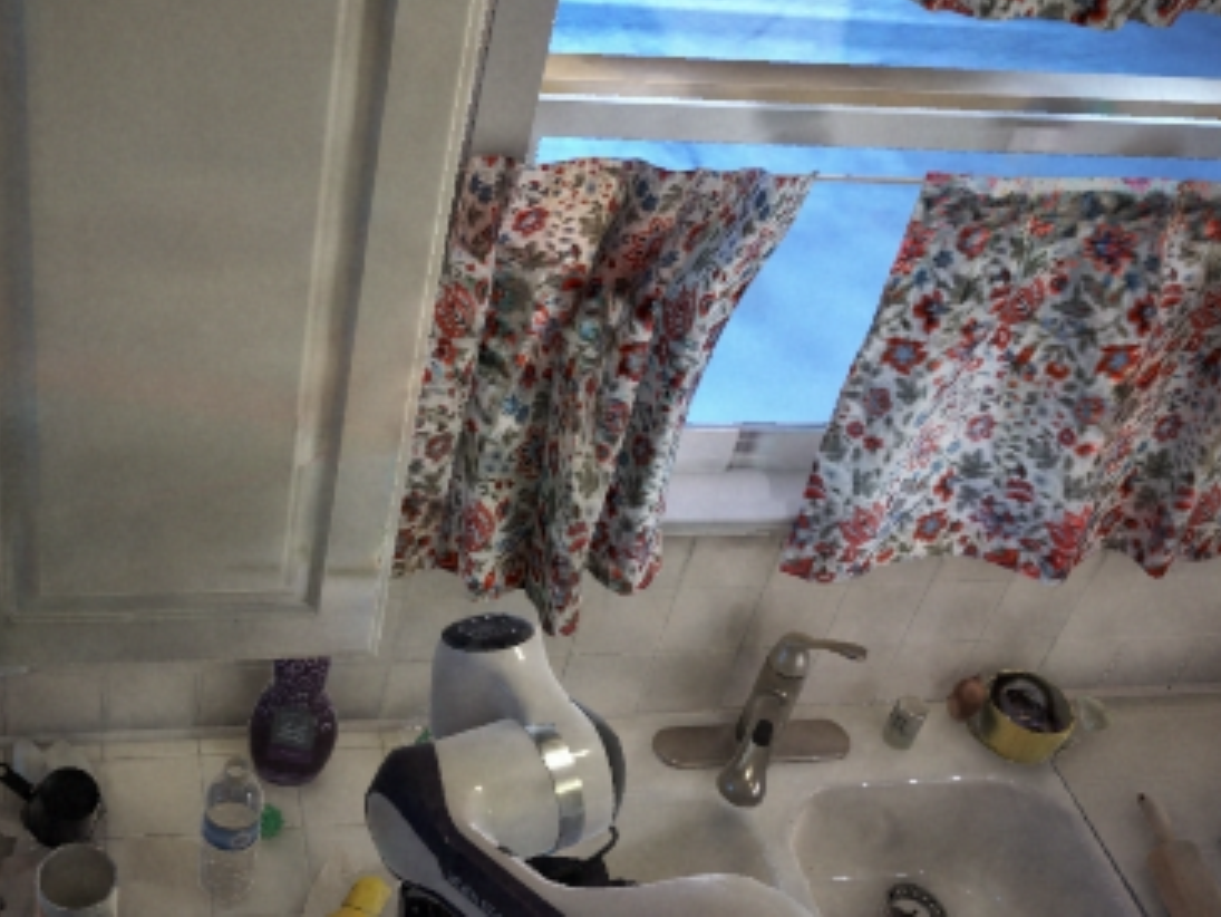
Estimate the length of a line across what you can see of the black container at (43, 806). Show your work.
True size ≈ 7.6 cm
Endpoints: (42, 842), (45, 776)
Size in the image = sqrt((45 - 42)^2 + (842 - 776)^2) = 66 px
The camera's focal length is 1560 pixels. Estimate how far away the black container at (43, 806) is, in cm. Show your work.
Depth = focal length * true size / size in the image = 1560 * 7.6 / 66 = 179.6 cm
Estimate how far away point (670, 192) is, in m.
1.42
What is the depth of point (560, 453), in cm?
152.9
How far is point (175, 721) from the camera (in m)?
1.86
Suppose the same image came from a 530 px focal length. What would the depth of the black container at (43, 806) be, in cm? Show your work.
Depth = focal length * true size / size in the image = 530 * 7.6 / 66 = 61.0 cm
